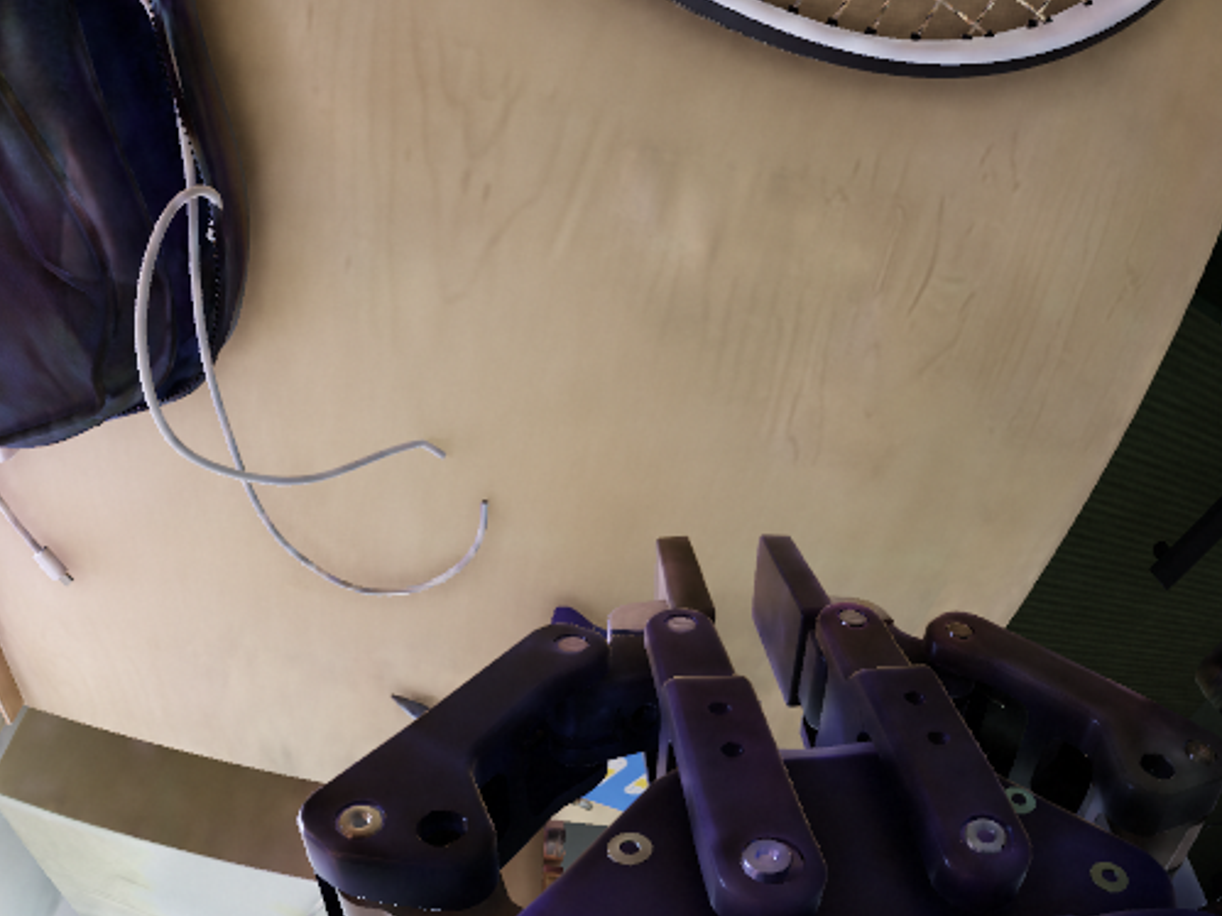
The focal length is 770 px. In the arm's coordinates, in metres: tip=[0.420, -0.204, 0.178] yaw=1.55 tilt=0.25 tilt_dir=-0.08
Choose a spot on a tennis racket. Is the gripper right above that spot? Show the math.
Tennis racket: pixel (1127, 3)
Spot straight below the gripper: (672, 356)
Offset right in the picture ≈ 0.141 m
Offset up in the picture ≈ 0.148 m
Picture right, in the arm's axes = (cos(yaw), sin(yaw)) = (cos(1.55), sin(1.55)) = (0.021, 1.000)
Picture up, in the arm's axes = (-sin(yaw), cos(yaw)) = (-1.000, 0.021)
Move = offset right × picture right + offset up × picture up = 0.141 × (0.021, 1.000) + 0.148 × (-1.000, 0.021) = (-0.145, 0.144) m
Goal = tip + move = (0.420, -0.204) + (-0.145, 0.144) = (0.275, -0.060) m
Length of the move = √((-0.145)² + 0.144²) = 0.204 m
Lined up (within 0.02 m)? 0.204 ≥ 0.02, so no
